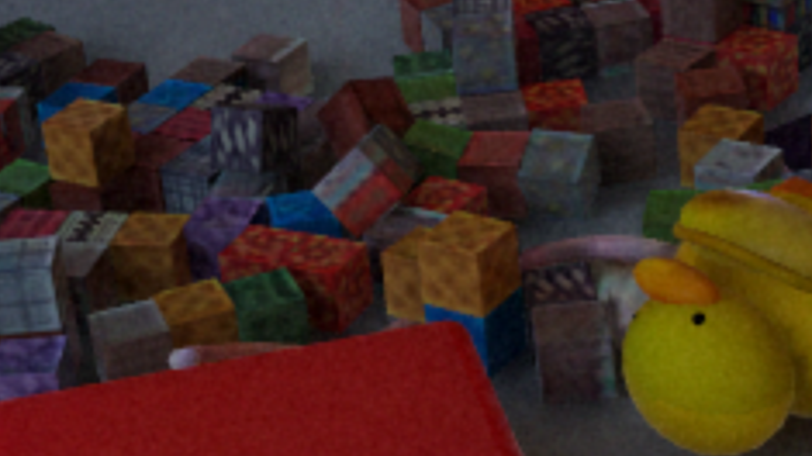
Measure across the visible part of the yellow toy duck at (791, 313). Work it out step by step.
Real size ≈ 6.2 cm
Edges: (770, 186), (809, 417)
Apparent size = √((809 − 770)² + (417 − 186)²) = 234 px
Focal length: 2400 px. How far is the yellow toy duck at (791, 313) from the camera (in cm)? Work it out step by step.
Depth = focal length × real size ÷ apparent size = 2400 × 6.2 ÷ 234 = 63.6 cm
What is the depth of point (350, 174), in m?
0.72
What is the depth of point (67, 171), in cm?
76.7
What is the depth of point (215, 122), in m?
0.76
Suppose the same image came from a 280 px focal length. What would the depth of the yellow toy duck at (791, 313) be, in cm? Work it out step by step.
Depth = focal length × real size ÷ apparent size = 280 × 6.2 ÷ 234 = 7.4 cm
